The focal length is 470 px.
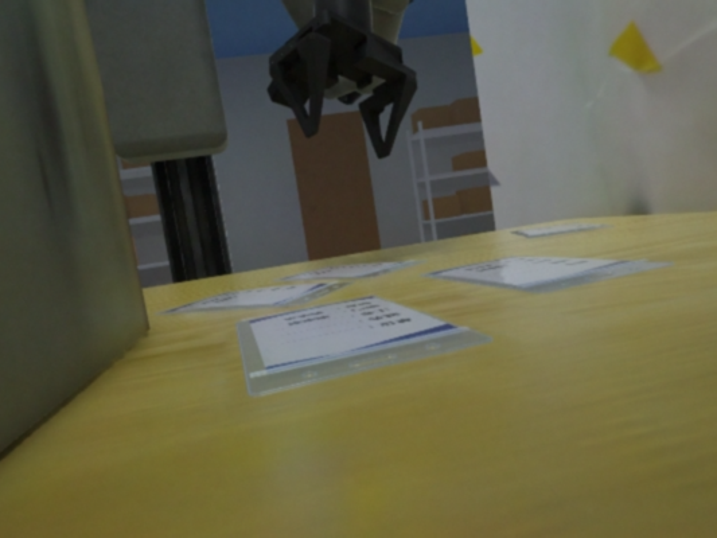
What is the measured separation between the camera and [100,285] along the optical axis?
190 millimetres

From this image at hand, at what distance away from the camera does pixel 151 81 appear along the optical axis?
25.68 inches

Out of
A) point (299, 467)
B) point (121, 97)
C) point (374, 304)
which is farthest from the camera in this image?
point (121, 97)

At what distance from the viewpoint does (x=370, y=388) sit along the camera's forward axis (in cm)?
12.3

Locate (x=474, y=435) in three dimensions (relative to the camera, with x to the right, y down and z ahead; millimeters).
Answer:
(22, 31, 91)

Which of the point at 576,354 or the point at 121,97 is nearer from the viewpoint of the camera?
the point at 576,354

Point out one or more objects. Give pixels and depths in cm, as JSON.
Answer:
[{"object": "white id card", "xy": [338, 275], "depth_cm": 38.1}]

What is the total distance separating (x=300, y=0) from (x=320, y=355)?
69.5 centimetres

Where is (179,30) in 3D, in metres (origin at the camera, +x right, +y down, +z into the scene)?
(-0.254, -0.339, 0.657)

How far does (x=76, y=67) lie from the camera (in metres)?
0.205

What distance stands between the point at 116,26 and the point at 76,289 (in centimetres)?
62.8

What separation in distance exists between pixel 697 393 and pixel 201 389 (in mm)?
123

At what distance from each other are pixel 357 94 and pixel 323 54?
418 mm

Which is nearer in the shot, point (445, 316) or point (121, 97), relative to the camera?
point (445, 316)

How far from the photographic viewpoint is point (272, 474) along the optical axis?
0.086m

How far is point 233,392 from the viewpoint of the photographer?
0.440 feet

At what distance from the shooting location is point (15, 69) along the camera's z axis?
146 mm

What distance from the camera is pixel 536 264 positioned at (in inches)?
11.04
